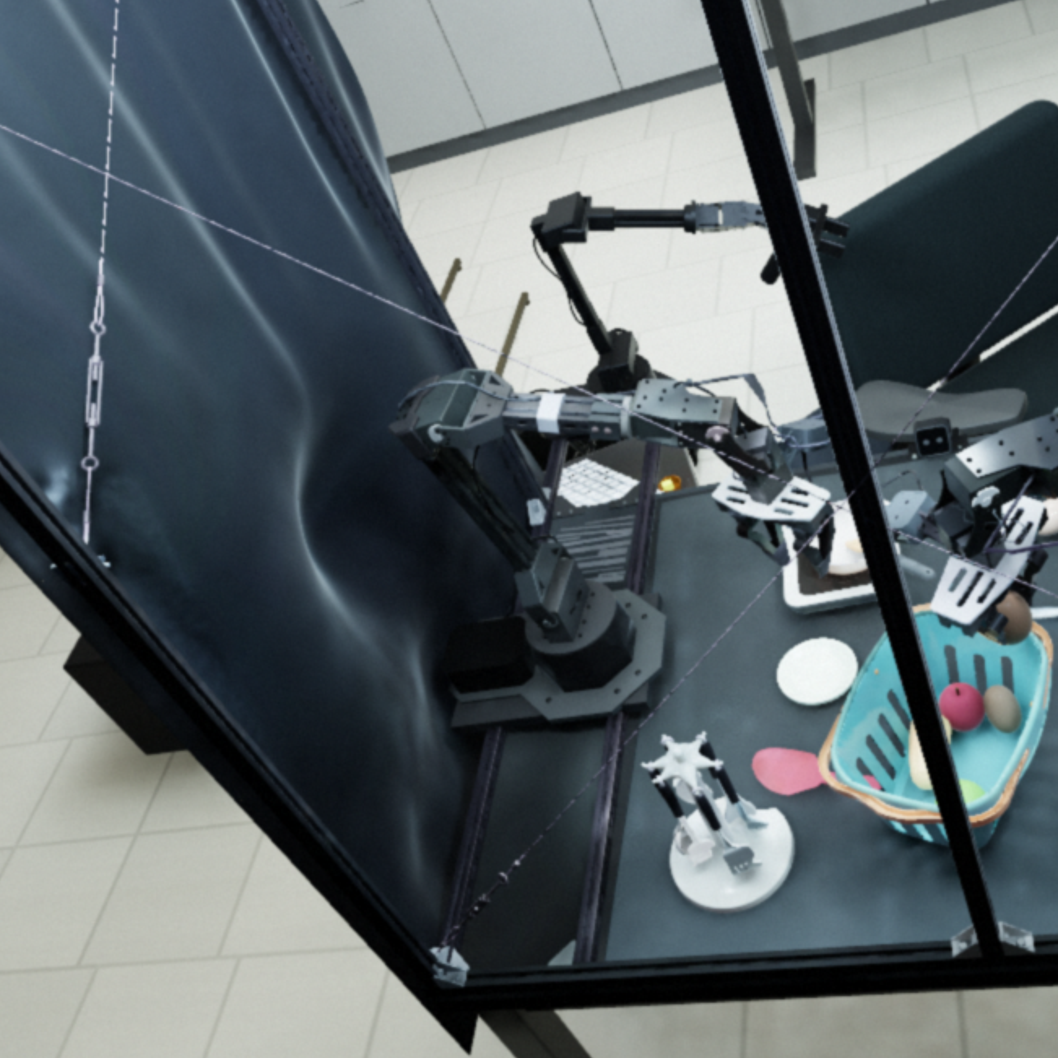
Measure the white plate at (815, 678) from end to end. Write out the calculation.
Real span ≈ 9.8 cm
Endpoints: (781, 689), (853, 653)
Apparent span = sqrt((853 - 781)^2 + (689 - 653)^2) = 80 px
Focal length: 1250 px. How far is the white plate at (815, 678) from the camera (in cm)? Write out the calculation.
Distance from the camera = focal length * real span / apparent span = 1250 * 9.8 / 80 = 153.1 cm
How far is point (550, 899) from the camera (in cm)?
141.8
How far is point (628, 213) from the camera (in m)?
1.811
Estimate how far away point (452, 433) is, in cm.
133.7
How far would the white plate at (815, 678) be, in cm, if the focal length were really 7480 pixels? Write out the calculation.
Distance from the camera = focal length * real span / apparent span = 7480 * 9.8 / 80 = 916.3 cm
